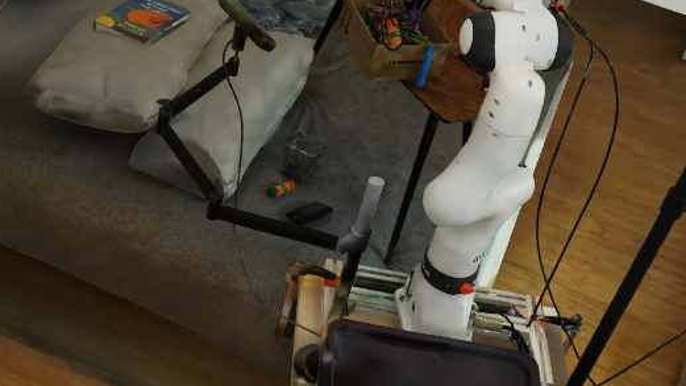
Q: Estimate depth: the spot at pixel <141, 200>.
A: 2.94 meters
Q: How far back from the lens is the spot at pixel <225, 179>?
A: 2.88 meters
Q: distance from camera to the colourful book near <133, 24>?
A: 3.06 meters
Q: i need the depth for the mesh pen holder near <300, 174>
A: 3.16 meters
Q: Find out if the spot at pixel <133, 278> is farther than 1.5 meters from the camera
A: Yes
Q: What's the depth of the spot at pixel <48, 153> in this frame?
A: 2.99 meters
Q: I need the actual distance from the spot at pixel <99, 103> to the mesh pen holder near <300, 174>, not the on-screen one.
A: 0.61 meters
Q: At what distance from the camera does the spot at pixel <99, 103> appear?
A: 2.88 meters
